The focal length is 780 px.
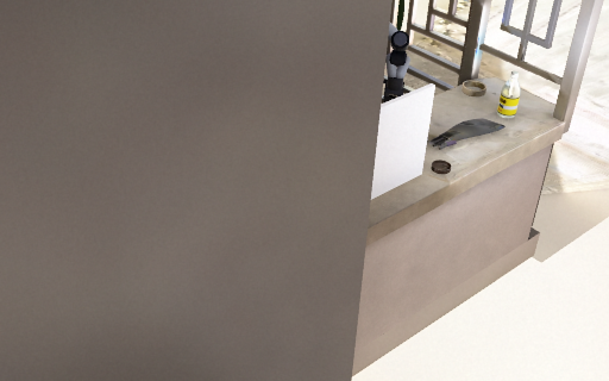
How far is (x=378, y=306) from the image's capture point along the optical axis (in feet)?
8.58

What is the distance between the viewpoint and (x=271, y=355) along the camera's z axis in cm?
211.0

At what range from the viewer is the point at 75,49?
128.4 cm

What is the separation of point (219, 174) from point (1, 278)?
48.2 centimetres

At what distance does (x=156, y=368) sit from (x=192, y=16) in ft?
2.77

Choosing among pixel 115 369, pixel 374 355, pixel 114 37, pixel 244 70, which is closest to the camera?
pixel 114 37

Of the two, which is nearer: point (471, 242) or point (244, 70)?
point (244, 70)

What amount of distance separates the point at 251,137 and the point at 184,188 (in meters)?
0.18

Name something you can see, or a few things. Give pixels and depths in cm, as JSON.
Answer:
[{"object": "dark grey glove", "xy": [468, 132], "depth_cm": 275.7}, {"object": "tape roll", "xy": [483, 89], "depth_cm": 302.2}, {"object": "bottle", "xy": [513, 85], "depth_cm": 282.3}]

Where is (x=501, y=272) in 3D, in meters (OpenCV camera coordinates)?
(0.803, 0.332, 3.164)

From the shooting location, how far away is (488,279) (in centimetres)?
311.0

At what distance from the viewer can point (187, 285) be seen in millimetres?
1745

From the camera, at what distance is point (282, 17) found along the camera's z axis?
1.56m

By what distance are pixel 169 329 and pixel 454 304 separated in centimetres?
152.9

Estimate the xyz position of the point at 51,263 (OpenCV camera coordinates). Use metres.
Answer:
(-0.476, 0.138, 1.460)

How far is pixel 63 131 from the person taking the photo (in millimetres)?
1342

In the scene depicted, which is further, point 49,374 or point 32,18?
point 49,374

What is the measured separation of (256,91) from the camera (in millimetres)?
1605
